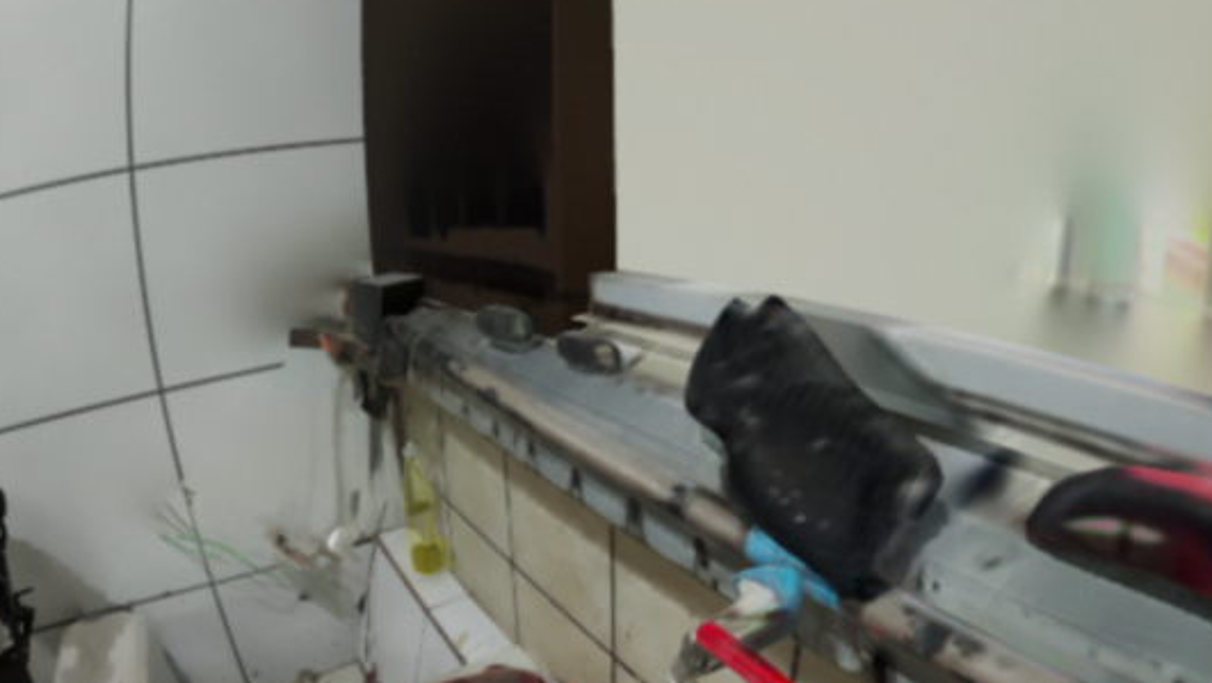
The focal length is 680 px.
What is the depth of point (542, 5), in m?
0.54
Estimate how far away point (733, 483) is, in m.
0.36
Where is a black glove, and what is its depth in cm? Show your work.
Pixel: (784, 394)
Edges: (732, 505), (856, 386)
Size in the image = √((856 - 732)² + (505 - 386)²) = 172 px
Actual size ≈ 9.1 cm
Depth = focal length · actual size / size in the image = 680 · 9.1 / 172 = 36.0 cm
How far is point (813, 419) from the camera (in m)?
0.34
